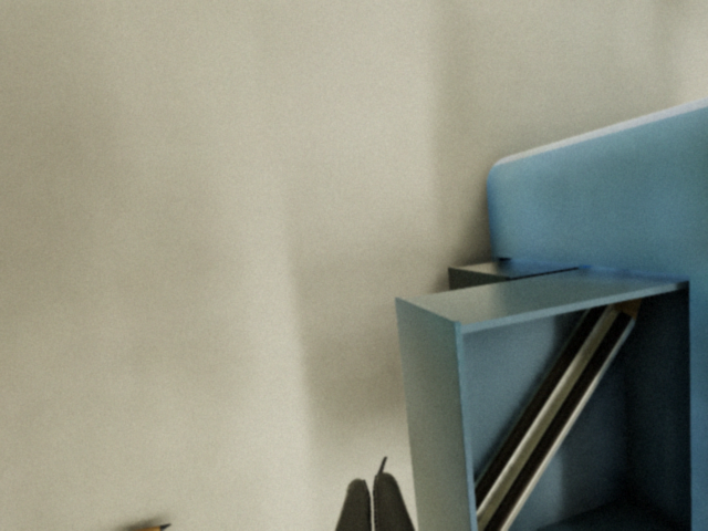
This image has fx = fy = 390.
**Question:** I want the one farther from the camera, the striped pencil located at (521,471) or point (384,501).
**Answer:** The striped pencil located at (521,471).

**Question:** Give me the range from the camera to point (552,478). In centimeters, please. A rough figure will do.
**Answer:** 15 centimeters.

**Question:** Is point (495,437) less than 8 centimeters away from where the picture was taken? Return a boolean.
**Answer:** False

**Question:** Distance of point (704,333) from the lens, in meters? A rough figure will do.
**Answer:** 0.10 meters.

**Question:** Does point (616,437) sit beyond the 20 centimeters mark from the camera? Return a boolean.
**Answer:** False

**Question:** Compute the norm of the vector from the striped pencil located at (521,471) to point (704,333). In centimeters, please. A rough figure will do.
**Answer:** 7 centimeters.

